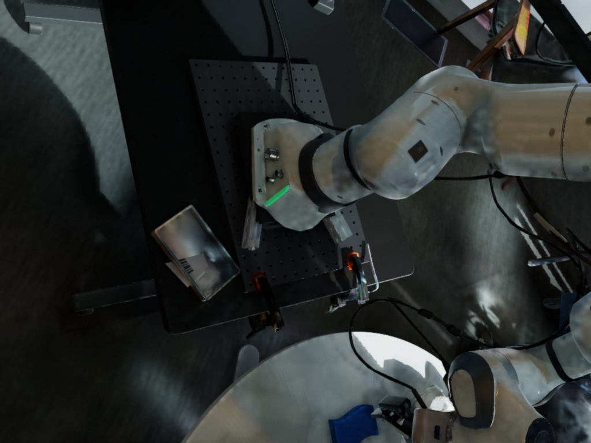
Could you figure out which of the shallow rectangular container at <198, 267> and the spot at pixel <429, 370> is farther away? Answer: the spot at pixel <429, 370>
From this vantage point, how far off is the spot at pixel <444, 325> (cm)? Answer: 84.1 cm
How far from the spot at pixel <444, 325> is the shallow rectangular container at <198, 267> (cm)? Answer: 42.5 cm
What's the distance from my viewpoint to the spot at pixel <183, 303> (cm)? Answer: 87.1 cm
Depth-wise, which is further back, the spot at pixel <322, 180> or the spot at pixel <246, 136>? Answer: the spot at pixel <246, 136>
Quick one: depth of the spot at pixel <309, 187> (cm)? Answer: 85.4 cm
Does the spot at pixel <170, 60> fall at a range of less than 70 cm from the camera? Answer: no
